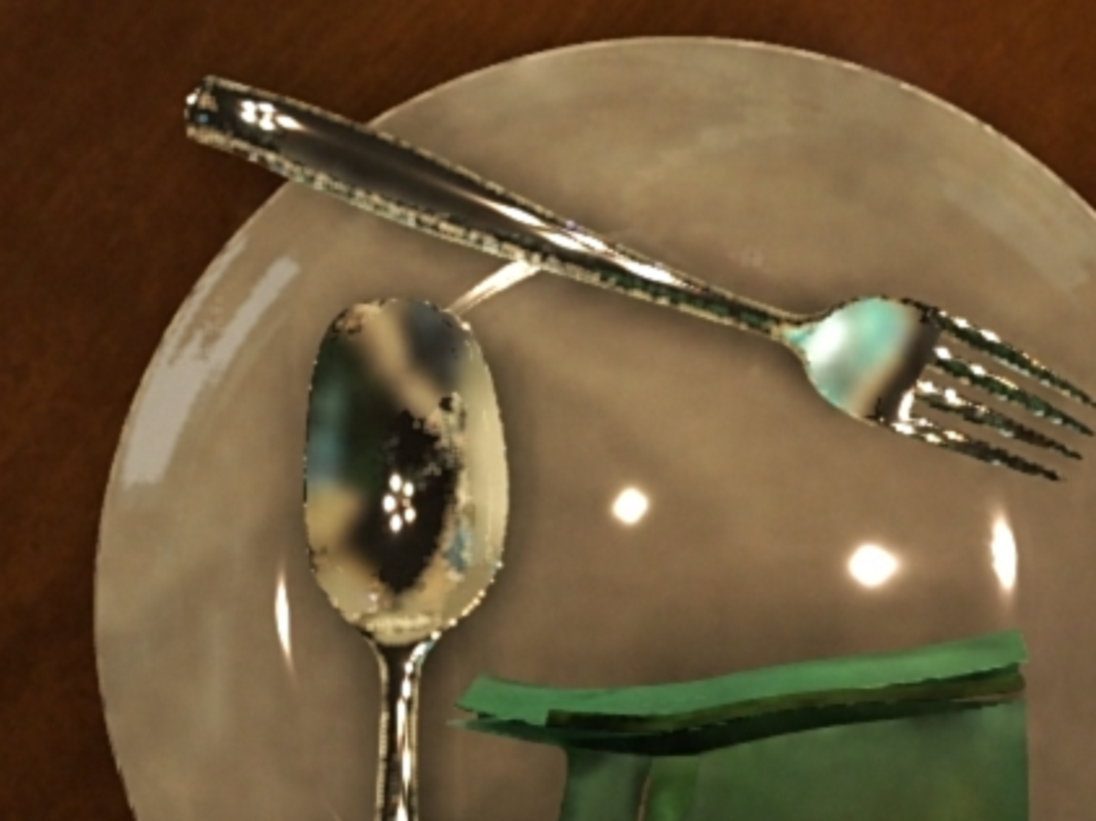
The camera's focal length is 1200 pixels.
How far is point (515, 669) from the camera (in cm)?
25.1
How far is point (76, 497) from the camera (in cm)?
25.4
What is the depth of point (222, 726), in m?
0.241
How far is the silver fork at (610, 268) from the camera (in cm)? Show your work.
True span ≈ 18.0 cm
Endpoints: (184, 126), (1087, 427)
Span in the image = √((1087 - 184)² + (427 - 126)²) = 952 px
Distance = focal length × true span / span in the image = 1200 × 18.0 / 952 = 22.7 cm
